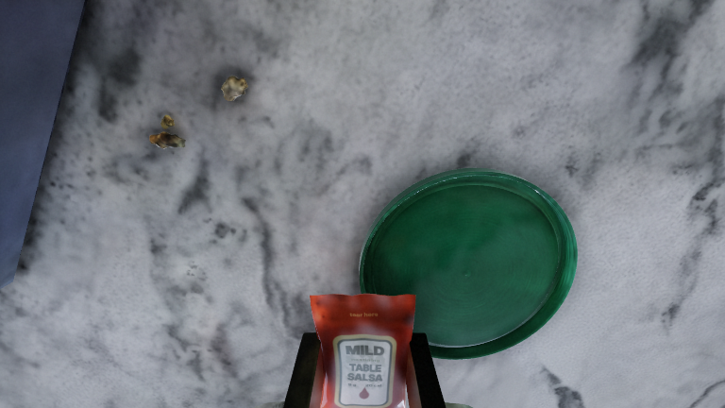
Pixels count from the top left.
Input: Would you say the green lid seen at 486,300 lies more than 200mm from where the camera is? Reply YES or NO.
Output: NO
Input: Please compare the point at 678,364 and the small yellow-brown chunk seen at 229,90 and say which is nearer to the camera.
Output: the small yellow-brown chunk seen at 229,90
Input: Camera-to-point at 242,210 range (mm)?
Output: 123mm
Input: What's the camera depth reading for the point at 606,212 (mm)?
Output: 126mm
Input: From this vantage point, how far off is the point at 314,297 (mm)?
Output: 105mm
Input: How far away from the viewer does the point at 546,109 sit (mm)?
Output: 112mm
